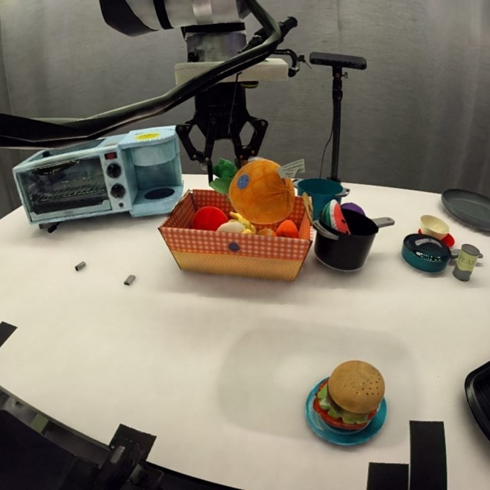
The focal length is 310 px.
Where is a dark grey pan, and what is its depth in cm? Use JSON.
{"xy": [462, 205], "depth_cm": 73.4}
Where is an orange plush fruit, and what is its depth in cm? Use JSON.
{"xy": [254, 195], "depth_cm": 37.1}
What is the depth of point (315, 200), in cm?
66.1
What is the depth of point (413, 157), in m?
1.201
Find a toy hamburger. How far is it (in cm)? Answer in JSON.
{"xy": [354, 401], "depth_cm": 25.9}
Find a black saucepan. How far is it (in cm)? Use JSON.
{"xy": [348, 254], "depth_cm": 49.8}
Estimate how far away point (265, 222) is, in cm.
39.8
